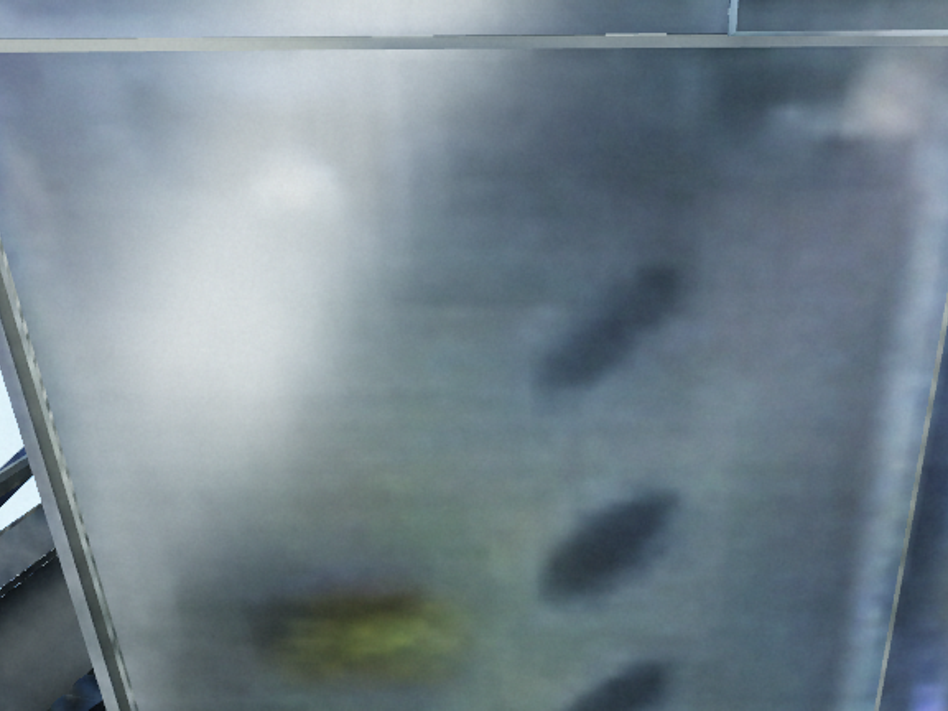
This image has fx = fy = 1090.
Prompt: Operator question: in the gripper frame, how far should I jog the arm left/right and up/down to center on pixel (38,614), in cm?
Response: left by 21.2, down by 24.2

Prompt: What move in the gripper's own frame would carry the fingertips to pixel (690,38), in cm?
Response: right by 0.8, up by 4.5, forward by 0.5

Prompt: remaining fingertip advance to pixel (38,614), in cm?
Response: 26.2

